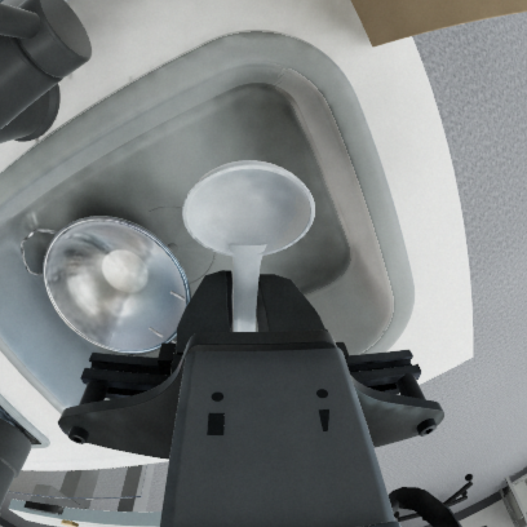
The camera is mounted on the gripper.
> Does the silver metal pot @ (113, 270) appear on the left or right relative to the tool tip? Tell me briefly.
Looks like left.
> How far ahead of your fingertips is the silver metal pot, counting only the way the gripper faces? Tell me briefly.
8.4 cm forward.
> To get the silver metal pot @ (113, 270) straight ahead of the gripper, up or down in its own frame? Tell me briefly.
Shift down.
